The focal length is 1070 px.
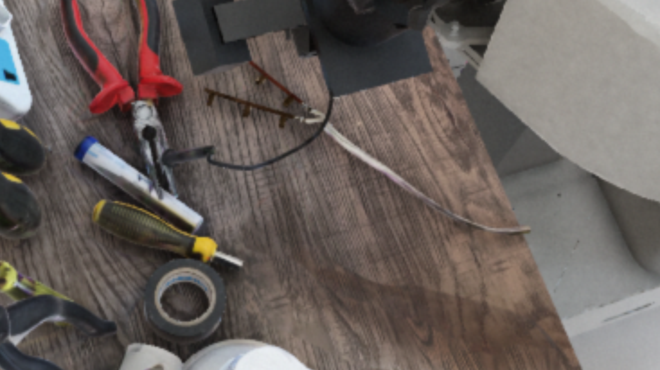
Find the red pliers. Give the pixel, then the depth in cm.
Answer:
(76, 36), 71.2 cm

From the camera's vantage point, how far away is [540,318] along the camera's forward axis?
0.71 metres

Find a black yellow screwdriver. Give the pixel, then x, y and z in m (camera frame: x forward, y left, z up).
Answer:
[13,155], at (0.647, 0.188, 0.018)

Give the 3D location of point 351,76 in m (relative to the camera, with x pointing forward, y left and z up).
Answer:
(0.605, -0.012, 0.061)

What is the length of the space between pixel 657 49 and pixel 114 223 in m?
0.37

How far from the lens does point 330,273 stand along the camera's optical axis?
2.292ft

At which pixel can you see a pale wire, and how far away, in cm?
(347,144), 72.9 cm

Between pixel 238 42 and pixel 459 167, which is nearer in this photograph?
pixel 238 42

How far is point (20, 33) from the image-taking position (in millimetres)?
728

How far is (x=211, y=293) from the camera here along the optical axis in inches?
26.01

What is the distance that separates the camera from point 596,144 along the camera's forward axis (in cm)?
46.9

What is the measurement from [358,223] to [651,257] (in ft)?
2.14

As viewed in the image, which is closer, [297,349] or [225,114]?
[297,349]

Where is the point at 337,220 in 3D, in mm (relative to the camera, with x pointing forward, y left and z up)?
(714, -5, -23)

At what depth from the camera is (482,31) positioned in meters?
0.51

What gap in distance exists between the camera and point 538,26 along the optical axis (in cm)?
45.5

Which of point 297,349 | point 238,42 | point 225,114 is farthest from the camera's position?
point 225,114

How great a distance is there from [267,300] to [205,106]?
14.1 centimetres

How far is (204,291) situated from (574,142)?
29.1 cm

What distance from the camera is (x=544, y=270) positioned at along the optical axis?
49.77 inches
